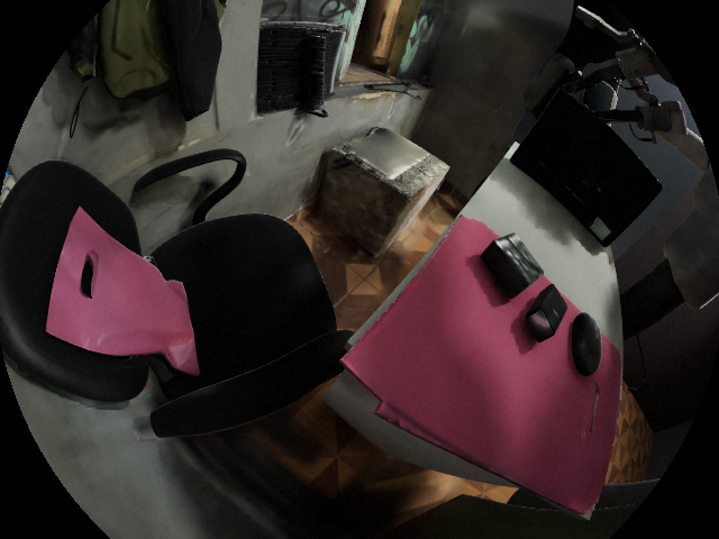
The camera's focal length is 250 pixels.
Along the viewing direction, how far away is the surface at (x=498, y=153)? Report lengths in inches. 50.9
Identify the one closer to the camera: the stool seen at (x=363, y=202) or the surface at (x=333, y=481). surface at (x=333, y=481)
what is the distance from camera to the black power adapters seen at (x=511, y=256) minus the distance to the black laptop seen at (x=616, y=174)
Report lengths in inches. -3.4
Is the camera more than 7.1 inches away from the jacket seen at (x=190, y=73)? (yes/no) Yes
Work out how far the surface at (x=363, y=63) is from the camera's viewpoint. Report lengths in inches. 50.4
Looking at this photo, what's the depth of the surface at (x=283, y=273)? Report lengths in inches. 24.7
